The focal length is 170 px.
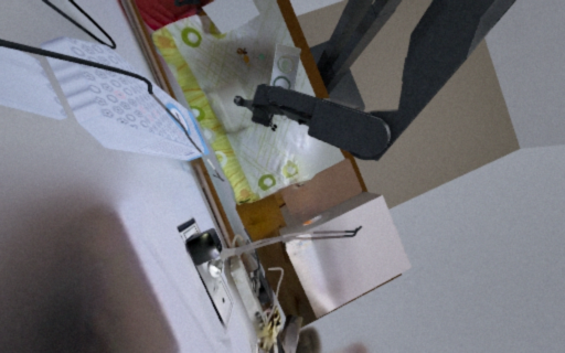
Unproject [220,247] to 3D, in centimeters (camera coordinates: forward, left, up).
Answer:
(42.0, 15.3, -17.5)

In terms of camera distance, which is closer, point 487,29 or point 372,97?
point 487,29

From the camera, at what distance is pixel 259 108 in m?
0.494

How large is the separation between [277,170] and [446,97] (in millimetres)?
1938

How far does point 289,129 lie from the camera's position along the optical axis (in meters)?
0.722

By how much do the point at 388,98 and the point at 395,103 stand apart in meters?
0.075

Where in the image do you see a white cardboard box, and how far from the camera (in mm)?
(292,74), 716 mm

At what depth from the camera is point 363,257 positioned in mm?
622

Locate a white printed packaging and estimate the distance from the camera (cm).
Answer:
(128, 126), 25.7 cm

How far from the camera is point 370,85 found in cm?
153.2

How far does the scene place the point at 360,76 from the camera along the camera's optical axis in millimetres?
1521

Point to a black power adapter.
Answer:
(202, 252)

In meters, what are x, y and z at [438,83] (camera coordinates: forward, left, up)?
(0.276, -0.252, 0.150)

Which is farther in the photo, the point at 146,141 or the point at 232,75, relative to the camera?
the point at 232,75

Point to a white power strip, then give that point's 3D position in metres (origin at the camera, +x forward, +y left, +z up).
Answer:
[253,308], at (0.513, 0.088, -0.395)

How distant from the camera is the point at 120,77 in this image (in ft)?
0.886

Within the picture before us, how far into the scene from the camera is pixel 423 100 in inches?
11.55

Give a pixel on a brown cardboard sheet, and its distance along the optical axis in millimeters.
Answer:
(300, 201), 702 millimeters

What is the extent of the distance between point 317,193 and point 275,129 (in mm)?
316

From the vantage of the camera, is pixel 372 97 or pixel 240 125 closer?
pixel 240 125

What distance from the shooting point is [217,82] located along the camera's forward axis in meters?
0.687

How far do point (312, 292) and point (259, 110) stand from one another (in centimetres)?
63.6
